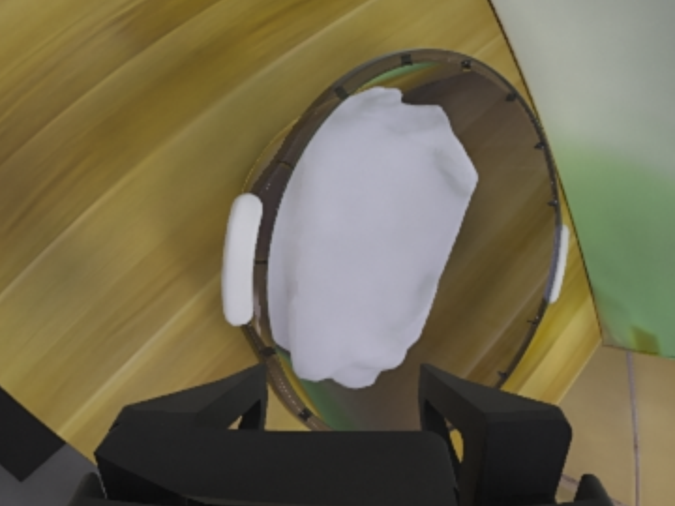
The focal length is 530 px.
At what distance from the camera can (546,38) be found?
63.5cm

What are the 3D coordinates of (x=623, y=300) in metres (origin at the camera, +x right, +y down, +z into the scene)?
(0.530, 0.083, 0.882)

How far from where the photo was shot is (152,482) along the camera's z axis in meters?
0.088

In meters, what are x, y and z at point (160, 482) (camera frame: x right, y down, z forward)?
(-0.033, 0.042, 0.088)

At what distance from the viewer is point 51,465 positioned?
36.77 inches

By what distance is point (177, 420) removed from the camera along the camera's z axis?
0.332 feet

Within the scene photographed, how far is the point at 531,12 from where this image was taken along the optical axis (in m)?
0.620

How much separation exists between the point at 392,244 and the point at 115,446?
0.432m

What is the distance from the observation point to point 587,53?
2.003ft

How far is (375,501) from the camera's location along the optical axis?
0.081 meters

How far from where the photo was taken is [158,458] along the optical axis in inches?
3.66

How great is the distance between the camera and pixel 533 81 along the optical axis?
700 mm

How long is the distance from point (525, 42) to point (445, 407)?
0.662 meters

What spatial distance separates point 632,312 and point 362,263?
2.184ft

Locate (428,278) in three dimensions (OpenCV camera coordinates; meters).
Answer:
(0.095, 0.026, 0.549)

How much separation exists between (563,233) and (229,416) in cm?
52.1
